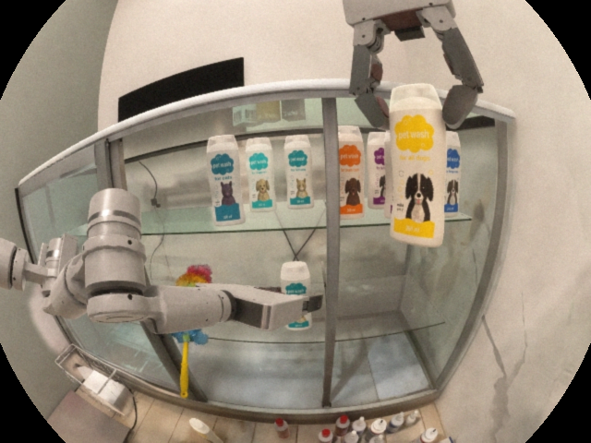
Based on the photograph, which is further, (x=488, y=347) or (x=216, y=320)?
(x=488, y=347)

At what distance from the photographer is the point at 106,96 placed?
810 mm

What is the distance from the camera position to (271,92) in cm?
31.7

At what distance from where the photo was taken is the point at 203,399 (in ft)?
1.881

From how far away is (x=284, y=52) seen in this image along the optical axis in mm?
763

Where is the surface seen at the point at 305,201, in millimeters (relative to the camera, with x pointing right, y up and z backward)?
(26, 53, -586)

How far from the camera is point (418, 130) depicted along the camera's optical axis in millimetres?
208

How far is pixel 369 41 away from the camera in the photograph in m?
0.207

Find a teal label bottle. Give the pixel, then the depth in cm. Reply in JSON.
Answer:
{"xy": [295, 183], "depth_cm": 57.5}

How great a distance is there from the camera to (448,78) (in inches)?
19.89

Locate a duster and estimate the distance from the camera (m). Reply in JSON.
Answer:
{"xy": [195, 334], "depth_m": 0.500}

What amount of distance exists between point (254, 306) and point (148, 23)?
60.81 inches

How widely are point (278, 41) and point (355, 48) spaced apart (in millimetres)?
788

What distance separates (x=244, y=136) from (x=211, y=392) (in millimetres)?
1043

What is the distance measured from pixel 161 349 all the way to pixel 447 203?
0.863m

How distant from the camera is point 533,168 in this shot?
0.266 meters

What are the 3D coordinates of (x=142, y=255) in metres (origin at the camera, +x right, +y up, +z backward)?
(-0.150, -0.033, -0.178)

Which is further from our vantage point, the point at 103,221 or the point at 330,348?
the point at 330,348

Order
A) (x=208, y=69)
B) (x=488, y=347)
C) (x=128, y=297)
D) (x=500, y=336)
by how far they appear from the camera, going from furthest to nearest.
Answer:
1. (x=208, y=69)
2. (x=488, y=347)
3. (x=500, y=336)
4. (x=128, y=297)

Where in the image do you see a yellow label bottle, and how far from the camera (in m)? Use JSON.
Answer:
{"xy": [419, 201], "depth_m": 0.229}
